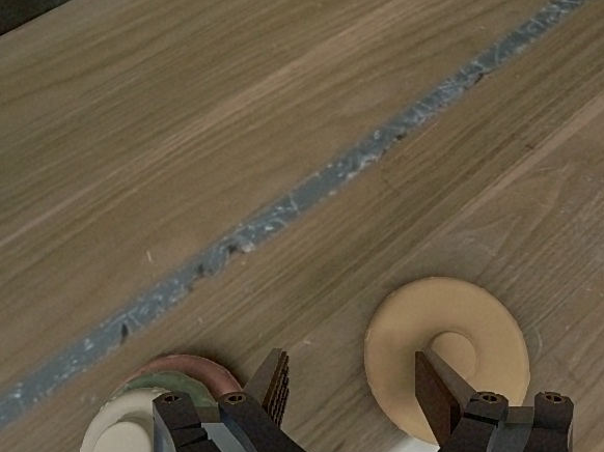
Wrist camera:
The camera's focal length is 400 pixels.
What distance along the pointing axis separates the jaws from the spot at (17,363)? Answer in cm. 6.1cm.
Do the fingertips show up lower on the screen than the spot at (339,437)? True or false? False.
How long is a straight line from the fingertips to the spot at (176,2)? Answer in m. 0.328m.
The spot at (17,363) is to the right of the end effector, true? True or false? False.
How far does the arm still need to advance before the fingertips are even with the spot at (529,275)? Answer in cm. 7.7cm.
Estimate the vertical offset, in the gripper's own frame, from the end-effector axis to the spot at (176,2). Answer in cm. Up: 25.0cm.
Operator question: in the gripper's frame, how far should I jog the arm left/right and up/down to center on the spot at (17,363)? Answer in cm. Left: 19.9cm, down: 1.9cm.
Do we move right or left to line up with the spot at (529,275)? Right.
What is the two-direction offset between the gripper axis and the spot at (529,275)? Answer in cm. Right: 11.8cm, up: 3.2cm.
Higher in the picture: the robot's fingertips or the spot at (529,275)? The spot at (529,275).
